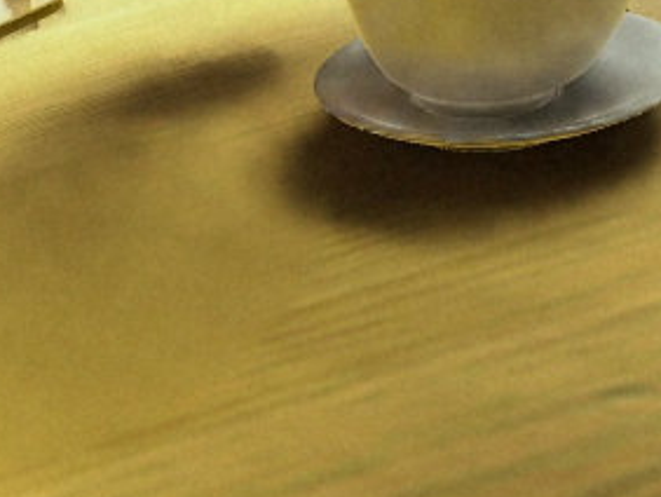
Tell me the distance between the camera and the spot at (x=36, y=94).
25.2 centimetres
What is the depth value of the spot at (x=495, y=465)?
9.8 centimetres
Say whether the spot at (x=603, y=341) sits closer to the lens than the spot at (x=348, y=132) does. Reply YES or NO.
YES
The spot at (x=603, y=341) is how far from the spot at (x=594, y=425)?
1.7 centimetres
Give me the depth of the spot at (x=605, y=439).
10.0 centimetres
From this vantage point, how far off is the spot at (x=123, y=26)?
32.7 centimetres
